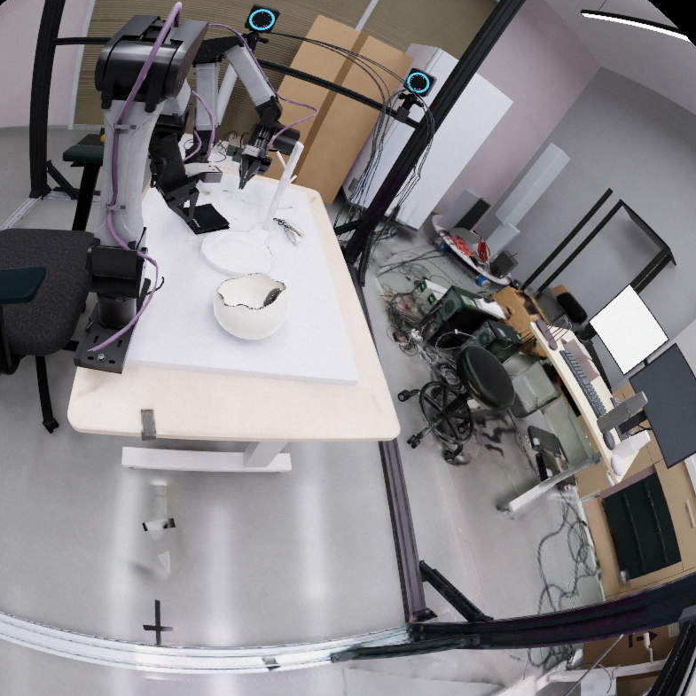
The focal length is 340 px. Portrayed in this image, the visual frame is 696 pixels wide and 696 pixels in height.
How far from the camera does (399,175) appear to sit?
174.0cm

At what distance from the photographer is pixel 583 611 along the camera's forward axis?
1.605 ft

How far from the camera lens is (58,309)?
63.3cm

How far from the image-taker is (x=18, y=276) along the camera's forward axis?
0.39 meters

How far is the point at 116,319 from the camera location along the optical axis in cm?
42.5

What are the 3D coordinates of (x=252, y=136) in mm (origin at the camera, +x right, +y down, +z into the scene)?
(-244, -571, 774)

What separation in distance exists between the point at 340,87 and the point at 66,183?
1588mm

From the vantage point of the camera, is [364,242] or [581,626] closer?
[581,626]

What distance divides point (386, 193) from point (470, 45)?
1011 mm

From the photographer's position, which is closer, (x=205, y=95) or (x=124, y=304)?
(x=124, y=304)

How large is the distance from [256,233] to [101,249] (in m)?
0.49

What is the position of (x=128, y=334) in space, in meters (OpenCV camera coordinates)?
(-0.333, -0.027, 0.446)

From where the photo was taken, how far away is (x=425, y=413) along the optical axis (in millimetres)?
1438

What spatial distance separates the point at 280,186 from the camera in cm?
74.6

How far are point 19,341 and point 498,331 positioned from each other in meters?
2.10

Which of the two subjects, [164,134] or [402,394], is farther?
[402,394]

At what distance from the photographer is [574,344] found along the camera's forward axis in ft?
4.57
